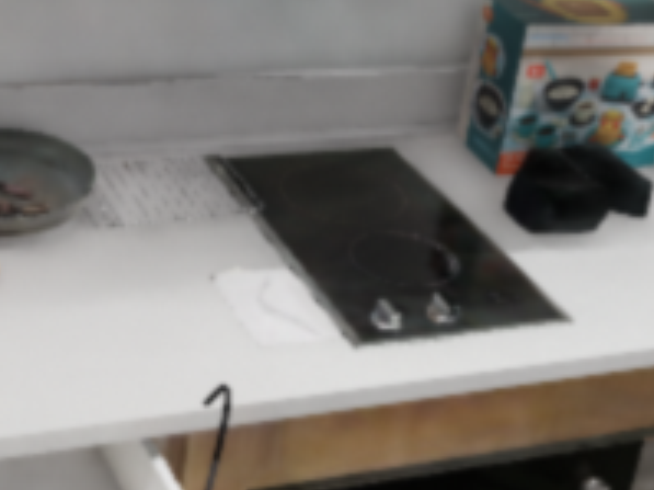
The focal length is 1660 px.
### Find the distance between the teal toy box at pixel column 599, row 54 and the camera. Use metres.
2.40 m from the camera.

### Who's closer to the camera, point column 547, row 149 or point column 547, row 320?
That would be point column 547, row 320.

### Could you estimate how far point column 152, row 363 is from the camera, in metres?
Close to 1.87 m.

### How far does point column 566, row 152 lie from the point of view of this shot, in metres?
Estimated at 2.43 m.

